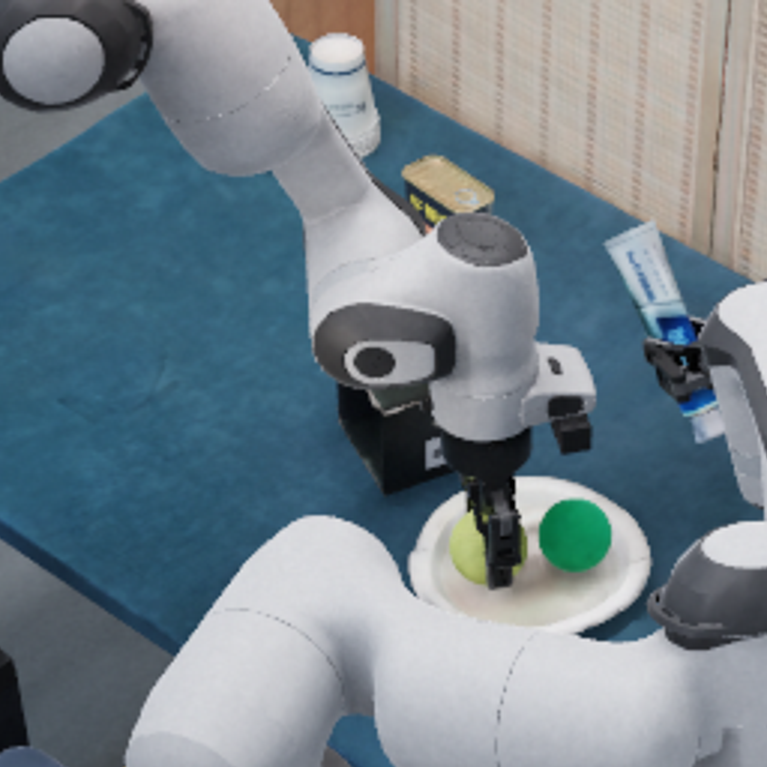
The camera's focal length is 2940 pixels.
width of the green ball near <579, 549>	0.06 meters
